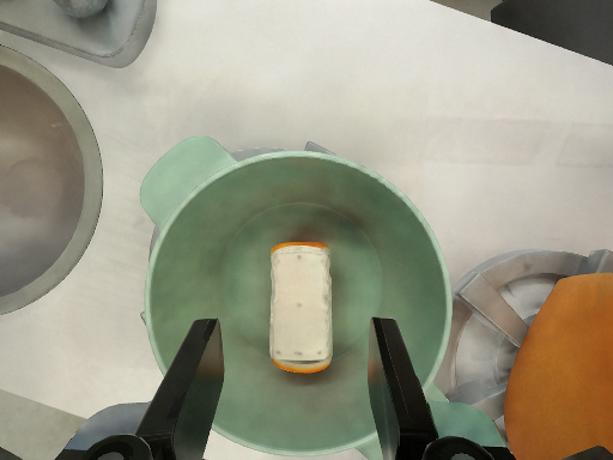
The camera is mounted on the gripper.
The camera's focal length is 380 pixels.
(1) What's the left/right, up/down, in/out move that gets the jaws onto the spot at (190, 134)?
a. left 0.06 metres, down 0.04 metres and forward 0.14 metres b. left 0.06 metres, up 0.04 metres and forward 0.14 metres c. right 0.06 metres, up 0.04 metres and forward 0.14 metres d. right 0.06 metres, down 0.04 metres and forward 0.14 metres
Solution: b.
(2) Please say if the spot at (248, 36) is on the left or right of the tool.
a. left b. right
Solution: a.
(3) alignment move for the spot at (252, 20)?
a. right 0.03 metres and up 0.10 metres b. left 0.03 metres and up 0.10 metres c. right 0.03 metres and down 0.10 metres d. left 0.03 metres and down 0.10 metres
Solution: b.
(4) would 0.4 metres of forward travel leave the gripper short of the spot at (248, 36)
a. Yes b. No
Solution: b.
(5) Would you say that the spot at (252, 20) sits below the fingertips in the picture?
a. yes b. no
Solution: b.
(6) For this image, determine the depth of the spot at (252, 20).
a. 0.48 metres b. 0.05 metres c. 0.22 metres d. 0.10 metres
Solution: c.
